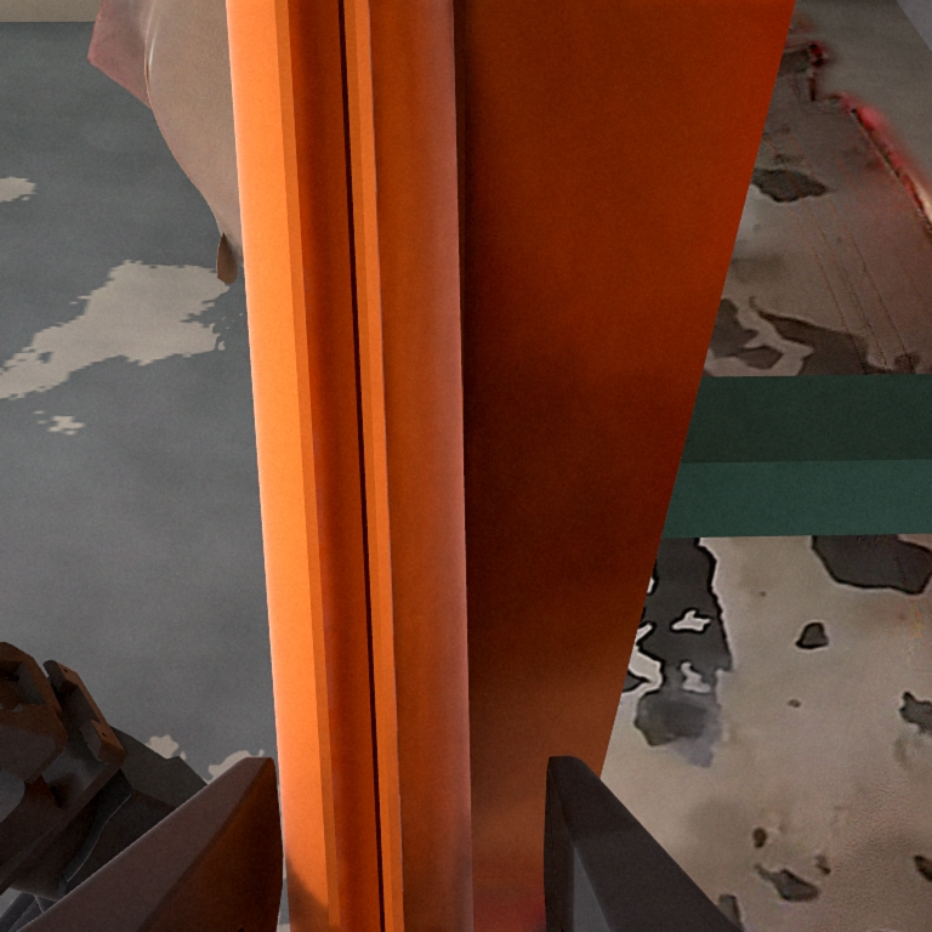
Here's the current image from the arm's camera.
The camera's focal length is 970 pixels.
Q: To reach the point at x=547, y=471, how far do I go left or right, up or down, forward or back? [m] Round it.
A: 0.01 metres to the right; 0.03 metres up; 0.02 metres forward
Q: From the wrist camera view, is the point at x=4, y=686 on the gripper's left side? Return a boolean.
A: True
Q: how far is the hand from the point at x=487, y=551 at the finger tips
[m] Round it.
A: 0.03 metres
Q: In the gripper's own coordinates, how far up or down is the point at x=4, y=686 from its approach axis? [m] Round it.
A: 0.16 metres down
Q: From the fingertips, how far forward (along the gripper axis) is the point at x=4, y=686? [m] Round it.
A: 0.25 metres
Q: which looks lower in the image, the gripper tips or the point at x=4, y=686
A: The gripper tips
